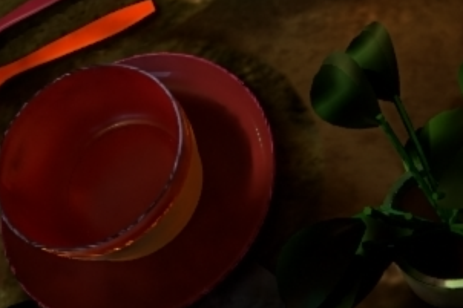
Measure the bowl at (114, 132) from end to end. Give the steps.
Actual span ≈ 12.2 cm
Edge pixels: (17, 234), (165, 86)
Span in the image = √((165 - 17)² + (234 - 86)²) = 209 px
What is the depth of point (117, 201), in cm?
39.5
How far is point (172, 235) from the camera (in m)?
0.38
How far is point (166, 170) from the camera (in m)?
0.40
